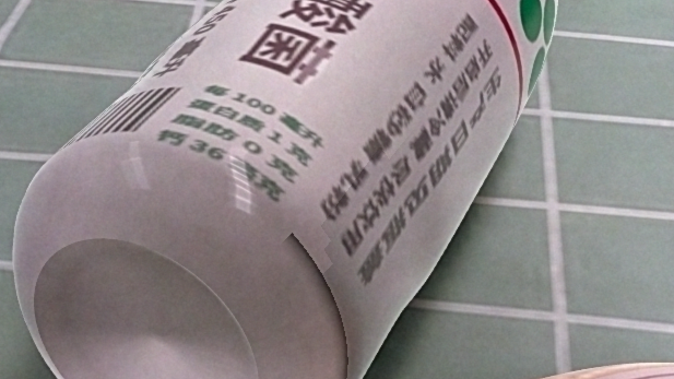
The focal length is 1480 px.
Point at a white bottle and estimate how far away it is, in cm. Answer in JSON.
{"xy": [429, 10], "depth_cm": 29.9}
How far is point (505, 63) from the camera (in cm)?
31.4
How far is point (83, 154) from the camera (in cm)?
25.1
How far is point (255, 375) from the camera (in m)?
0.25
